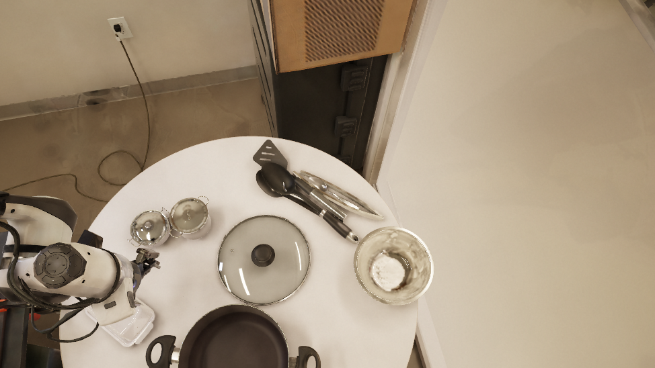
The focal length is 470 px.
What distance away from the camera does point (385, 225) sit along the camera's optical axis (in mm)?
1282

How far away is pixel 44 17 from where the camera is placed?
70.77 inches

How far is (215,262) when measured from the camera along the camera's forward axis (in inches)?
48.19

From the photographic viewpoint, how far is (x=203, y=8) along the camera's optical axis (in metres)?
1.930

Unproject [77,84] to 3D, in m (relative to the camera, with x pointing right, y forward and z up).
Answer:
(-1.161, 2.155, 0.461)

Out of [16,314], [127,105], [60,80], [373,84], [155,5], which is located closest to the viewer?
[16,314]

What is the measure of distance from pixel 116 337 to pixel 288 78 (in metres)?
0.858

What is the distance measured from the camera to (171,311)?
1.168 m

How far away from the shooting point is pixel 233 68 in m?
2.289

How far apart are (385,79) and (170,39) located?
3.507 feet

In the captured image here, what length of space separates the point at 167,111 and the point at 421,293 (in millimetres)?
1656

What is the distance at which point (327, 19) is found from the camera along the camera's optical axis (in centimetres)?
111.3

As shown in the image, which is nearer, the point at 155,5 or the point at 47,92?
the point at 155,5

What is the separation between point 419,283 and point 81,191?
163.7cm

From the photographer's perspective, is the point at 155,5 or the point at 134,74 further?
the point at 134,74

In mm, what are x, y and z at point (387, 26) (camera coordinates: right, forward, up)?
(151, 1188, 401)

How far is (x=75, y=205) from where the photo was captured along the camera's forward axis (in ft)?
6.739
